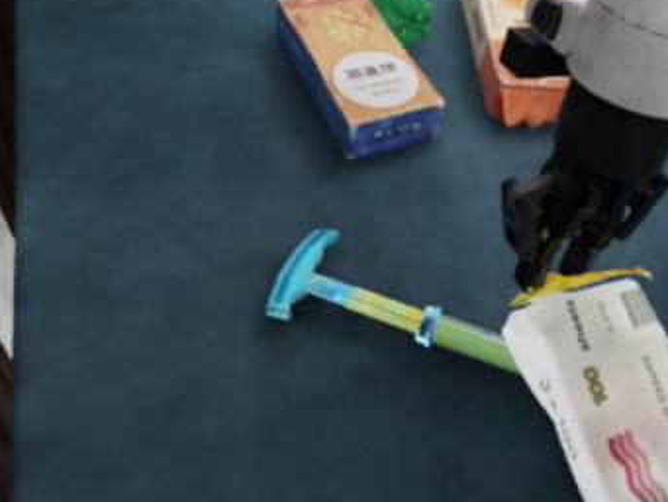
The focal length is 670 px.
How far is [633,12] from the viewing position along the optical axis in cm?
32.4

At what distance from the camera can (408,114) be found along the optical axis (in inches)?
23.94

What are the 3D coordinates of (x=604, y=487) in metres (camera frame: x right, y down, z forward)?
(0.164, 0.142, 0.409)

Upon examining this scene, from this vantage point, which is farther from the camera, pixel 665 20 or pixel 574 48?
pixel 574 48

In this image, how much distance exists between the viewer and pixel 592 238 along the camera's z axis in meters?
0.472

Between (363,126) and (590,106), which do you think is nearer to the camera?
(590,106)

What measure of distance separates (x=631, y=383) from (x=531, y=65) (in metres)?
0.216

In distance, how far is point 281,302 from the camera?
20.16 inches

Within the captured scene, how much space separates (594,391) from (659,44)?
223mm

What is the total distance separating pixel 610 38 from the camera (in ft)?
1.115

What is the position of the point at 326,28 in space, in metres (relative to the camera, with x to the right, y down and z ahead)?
(-0.008, -0.225, 0.667)

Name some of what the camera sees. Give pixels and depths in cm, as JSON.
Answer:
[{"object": "green plastic bottle", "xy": [406, 8], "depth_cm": 67.8}]

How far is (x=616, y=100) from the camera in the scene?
0.352m

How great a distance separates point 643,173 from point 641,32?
9.4cm

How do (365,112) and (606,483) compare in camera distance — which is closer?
(606,483)

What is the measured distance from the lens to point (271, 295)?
516 mm

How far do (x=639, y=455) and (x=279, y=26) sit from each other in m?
0.535

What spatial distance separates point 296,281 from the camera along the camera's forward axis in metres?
0.521
